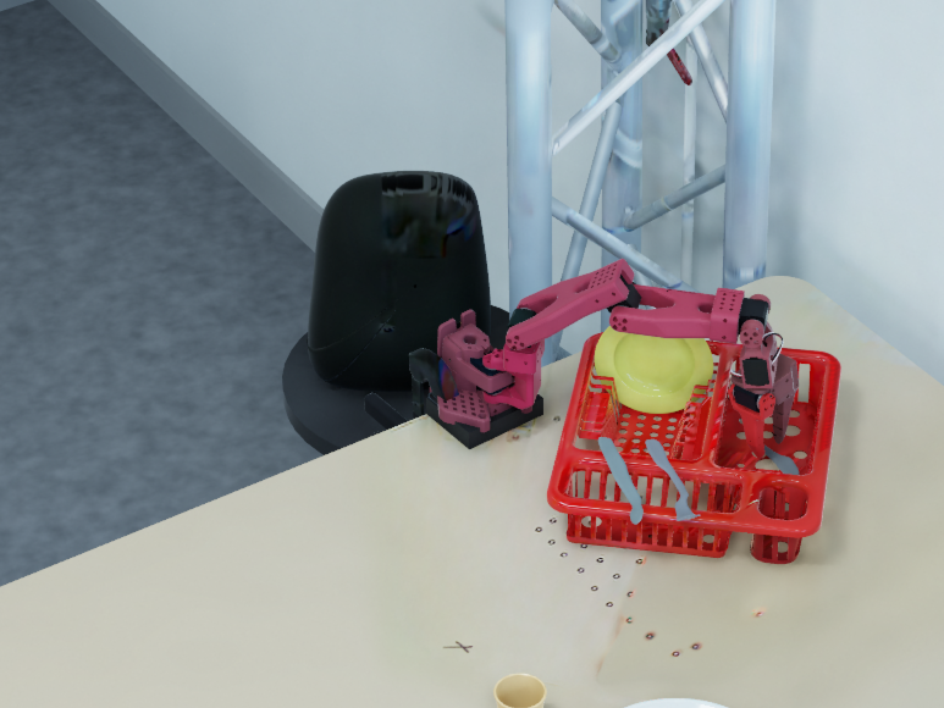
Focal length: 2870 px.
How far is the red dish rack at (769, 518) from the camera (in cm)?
293.4
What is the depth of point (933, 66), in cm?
306.5
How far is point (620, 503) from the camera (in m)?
2.879
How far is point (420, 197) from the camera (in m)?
3.348
